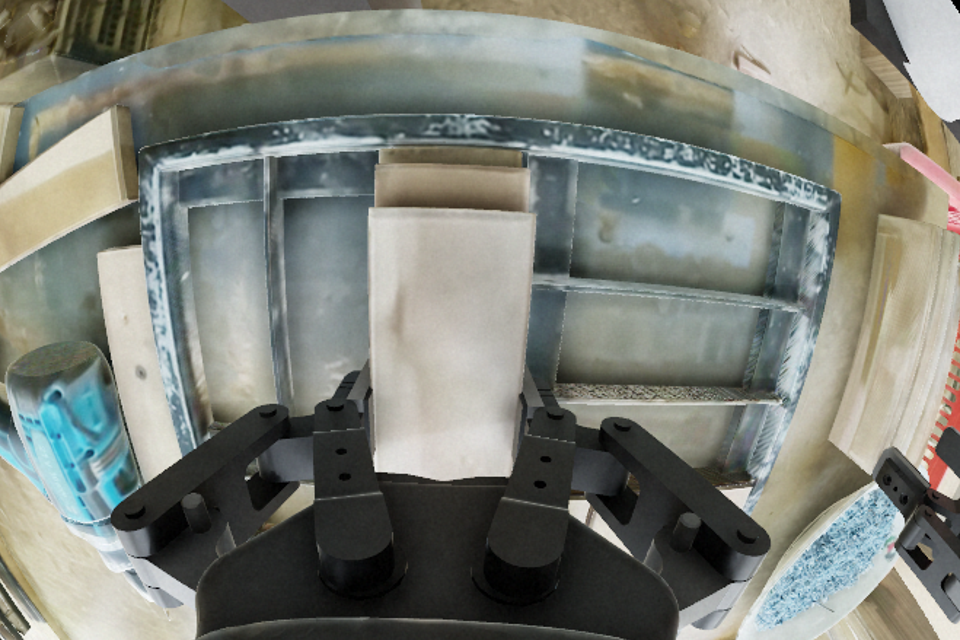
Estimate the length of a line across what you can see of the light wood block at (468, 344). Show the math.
Physical size ≈ 4.6 cm
Edge pixels: (368, 344), (525, 344)
Size in the image = 525 - 368 = 157 px
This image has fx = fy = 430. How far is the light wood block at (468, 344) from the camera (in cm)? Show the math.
Distance = focal length × physical size / size in the image = 430 × 4.6 / 157 = 12.6 cm
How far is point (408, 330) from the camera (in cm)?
12.3
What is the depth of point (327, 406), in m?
0.11
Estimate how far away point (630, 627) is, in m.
0.05
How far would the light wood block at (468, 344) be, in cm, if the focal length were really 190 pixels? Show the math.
Distance = focal length × physical size / size in the image = 190 × 4.6 / 157 = 5.6 cm
